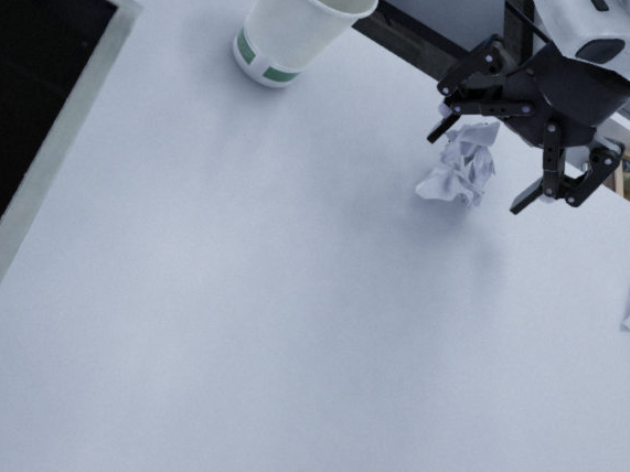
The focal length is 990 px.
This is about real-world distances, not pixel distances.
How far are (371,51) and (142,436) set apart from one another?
476 mm

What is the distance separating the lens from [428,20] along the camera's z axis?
117.3cm

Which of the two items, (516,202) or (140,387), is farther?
(516,202)

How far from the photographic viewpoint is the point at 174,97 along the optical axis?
2.513ft

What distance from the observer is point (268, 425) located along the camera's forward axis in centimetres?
65.5

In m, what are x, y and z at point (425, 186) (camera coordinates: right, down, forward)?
(0.091, -0.041, 0.834)

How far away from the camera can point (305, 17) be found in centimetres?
76.2

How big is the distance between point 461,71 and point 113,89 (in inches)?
10.78

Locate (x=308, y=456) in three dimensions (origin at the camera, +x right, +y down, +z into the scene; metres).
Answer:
(-0.005, 0.146, 0.660)

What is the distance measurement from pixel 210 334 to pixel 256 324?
40 millimetres

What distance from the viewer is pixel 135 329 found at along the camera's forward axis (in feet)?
2.089

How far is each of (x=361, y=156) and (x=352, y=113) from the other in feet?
0.154

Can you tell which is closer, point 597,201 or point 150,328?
point 150,328

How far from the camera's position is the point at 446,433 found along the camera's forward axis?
0.738 m

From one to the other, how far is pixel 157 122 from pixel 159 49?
0.077m

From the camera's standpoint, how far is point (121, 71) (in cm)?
75.0

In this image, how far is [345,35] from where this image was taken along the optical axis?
93.0cm

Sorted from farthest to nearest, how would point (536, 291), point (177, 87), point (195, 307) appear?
point (536, 291)
point (177, 87)
point (195, 307)

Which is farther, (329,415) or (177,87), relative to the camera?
(177,87)

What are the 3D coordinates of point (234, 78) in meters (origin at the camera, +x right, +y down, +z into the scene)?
(-0.066, -0.129, 0.815)

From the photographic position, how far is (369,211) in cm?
82.0

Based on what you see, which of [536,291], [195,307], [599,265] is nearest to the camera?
[195,307]

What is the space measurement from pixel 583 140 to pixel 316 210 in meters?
0.214
